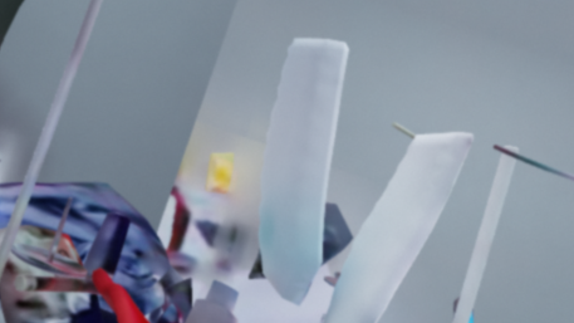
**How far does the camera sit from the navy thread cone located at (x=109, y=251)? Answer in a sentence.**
That's 113 cm.

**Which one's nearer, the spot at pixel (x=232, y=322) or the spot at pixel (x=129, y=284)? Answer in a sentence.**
The spot at pixel (x=232, y=322) is closer.

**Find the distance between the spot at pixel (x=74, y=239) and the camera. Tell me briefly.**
About 181 cm from the camera.

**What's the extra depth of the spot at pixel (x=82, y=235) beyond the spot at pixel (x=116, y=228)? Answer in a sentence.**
Depth difference is 70 cm.

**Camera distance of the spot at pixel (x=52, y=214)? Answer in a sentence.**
It's 188 cm away.

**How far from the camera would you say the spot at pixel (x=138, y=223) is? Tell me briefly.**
Approximately 196 cm.

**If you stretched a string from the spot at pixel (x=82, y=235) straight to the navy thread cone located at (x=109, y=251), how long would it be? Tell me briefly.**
Somewhere around 75 cm.

